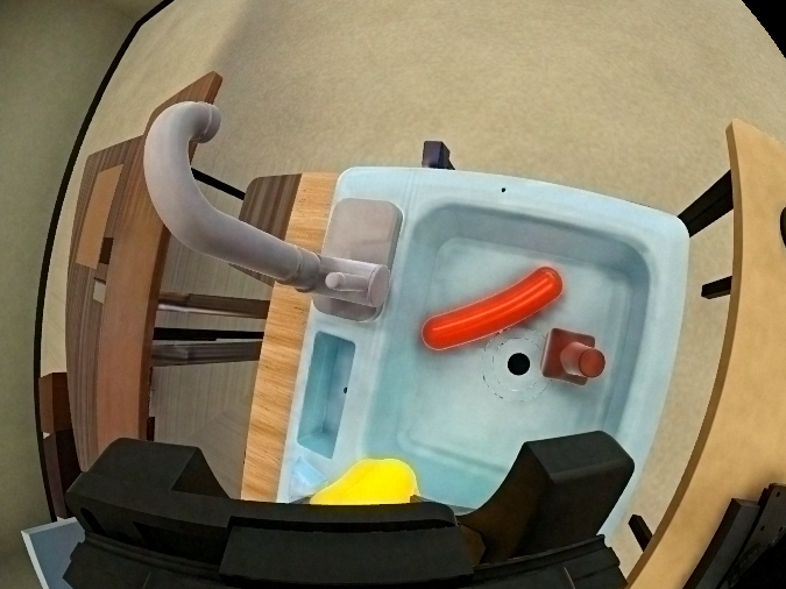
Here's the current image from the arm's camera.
how far till the fingertips are even with the grey toy faucet knob at [341, 284]
(in cm)
Answer: 4.9 cm
Which gripper-frame move puts the fingers right at the brown bottle at [568, 361]? (in cm)
Answer: 11.4 cm to the right, 5.5 cm up, 3.4 cm forward
need to line up on the grey toy faucet knob at [341, 284], how much each way
(in cm)
Answer: 0.7 cm to the left, 9.2 cm up
tool tip to the grey toy faucet spout at [178, 198], distance please
(in cm)
Answer: 15.4 cm
Need the left-right offset of the red orange toy sausage at [495, 314] wrt the fingertips. (in cm)
Answer: 9.9 cm to the right
The red orange toy sausage at [495, 314]: how far in front of the fingers, along the direction the hand points? (in cm)
Answer: 11.1 cm
